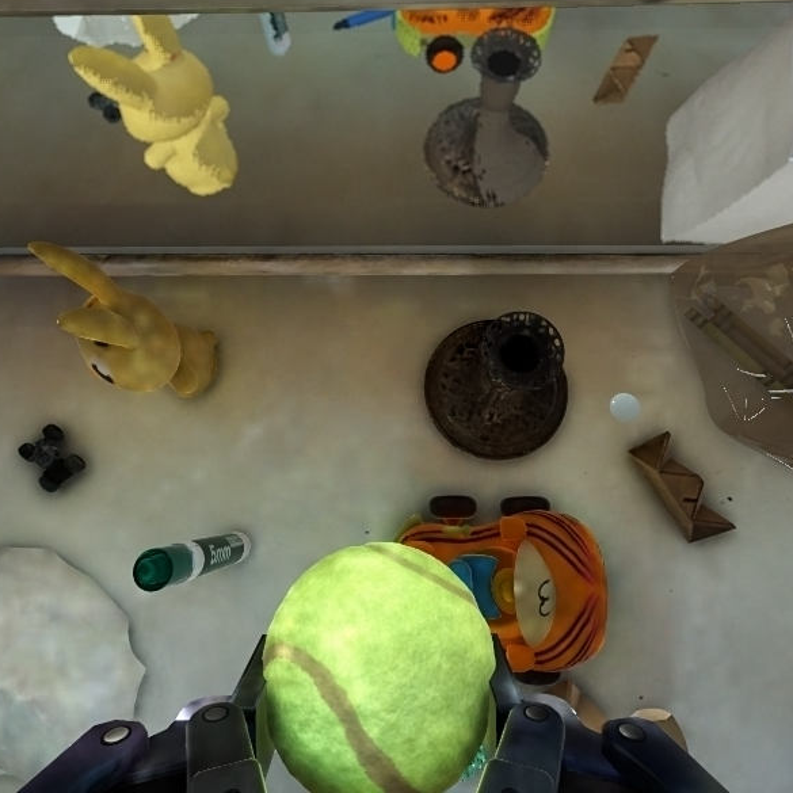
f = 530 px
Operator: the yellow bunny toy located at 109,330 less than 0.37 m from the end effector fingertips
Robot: yes
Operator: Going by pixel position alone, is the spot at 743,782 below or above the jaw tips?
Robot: below
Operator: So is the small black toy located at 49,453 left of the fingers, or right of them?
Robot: left
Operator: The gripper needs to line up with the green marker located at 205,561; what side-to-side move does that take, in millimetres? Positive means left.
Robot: 85
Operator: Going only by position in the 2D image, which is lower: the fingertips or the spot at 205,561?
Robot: the fingertips
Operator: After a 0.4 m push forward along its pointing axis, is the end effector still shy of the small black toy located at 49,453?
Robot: no
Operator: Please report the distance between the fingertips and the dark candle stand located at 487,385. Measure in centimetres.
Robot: 18.4
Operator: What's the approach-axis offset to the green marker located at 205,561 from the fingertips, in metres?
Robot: 0.089
